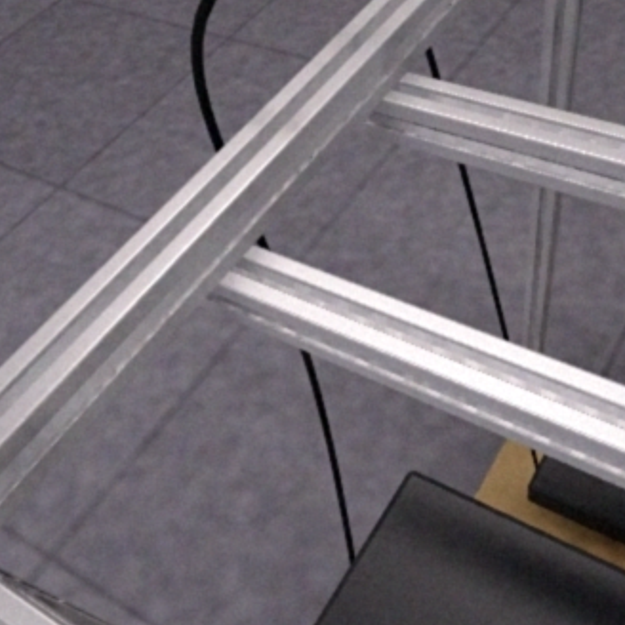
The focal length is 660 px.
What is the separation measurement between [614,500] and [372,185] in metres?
0.704

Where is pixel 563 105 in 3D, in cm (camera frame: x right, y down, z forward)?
(17.6, -14.3, 46.5)

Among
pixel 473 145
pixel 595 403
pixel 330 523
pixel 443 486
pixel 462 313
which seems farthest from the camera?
pixel 462 313

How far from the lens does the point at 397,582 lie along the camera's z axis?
369 millimetres

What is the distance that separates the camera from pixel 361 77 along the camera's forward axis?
0.255 metres

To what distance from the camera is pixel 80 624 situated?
22.1 cm

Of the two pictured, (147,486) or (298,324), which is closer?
(298,324)

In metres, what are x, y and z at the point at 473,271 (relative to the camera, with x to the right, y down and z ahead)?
(0.241, -0.059, 0.976)

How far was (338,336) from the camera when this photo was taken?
203 mm

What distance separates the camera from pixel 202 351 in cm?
98.9

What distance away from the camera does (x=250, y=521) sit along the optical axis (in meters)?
0.797

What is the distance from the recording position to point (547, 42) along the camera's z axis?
0.443 meters

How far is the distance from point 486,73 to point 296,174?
1.158 meters

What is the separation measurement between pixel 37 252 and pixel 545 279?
0.903 m

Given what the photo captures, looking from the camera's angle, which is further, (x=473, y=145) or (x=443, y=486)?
(x=443, y=486)

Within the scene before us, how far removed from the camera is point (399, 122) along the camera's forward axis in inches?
11.16

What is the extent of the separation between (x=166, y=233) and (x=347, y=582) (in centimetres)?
24.9

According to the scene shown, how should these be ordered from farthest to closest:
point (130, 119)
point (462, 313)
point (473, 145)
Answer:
point (130, 119)
point (462, 313)
point (473, 145)

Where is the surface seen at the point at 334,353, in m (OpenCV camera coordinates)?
(0.008, 0.014, 0.214)

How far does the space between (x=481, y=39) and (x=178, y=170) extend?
2.097ft

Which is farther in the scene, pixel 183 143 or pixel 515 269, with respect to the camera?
pixel 183 143

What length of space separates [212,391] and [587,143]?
763mm

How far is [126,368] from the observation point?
20.4 centimetres
